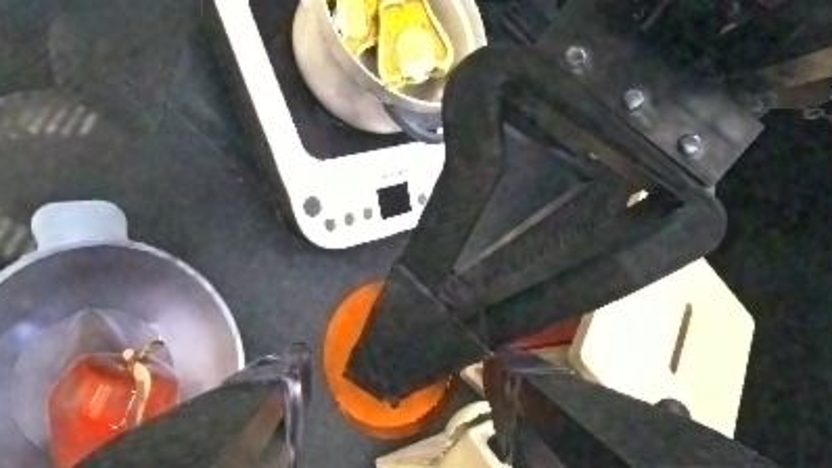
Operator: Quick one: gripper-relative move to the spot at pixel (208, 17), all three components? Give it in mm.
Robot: Left: 103 mm, up: 70 mm, forward: 251 mm.
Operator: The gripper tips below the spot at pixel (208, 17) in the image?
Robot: Yes.
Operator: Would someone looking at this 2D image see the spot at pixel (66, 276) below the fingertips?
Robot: No.
